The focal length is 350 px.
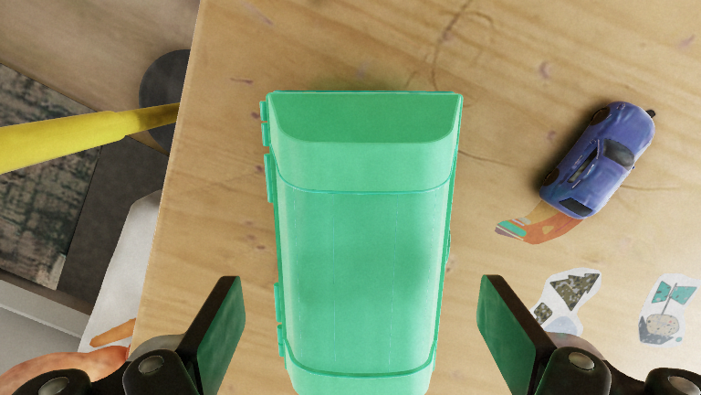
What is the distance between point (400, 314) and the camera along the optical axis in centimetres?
13.2

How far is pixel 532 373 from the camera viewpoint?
0.295 ft

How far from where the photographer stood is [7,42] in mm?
1046

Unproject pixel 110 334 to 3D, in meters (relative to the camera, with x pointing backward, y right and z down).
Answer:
(-0.749, -0.515, 0.293)

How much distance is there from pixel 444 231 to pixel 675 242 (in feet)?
0.62

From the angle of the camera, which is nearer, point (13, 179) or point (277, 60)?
point (277, 60)

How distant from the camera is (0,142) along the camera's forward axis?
18.52 inches

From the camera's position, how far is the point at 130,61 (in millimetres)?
1063

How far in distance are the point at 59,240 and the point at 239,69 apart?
1448 mm

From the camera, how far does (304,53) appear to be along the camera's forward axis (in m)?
0.19

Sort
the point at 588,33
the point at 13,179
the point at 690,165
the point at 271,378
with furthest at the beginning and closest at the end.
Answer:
1. the point at 13,179
2. the point at 271,378
3. the point at 690,165
4. the point at 588,33

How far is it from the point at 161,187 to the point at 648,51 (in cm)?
128.1

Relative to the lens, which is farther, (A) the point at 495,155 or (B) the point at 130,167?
(B) the point at 130,167

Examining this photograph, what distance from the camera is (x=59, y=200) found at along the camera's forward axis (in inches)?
47.13

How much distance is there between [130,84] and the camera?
1084mm

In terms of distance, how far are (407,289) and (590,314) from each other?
197 mm

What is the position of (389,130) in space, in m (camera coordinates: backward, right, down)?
(-0.116, 0.013, -0.022)
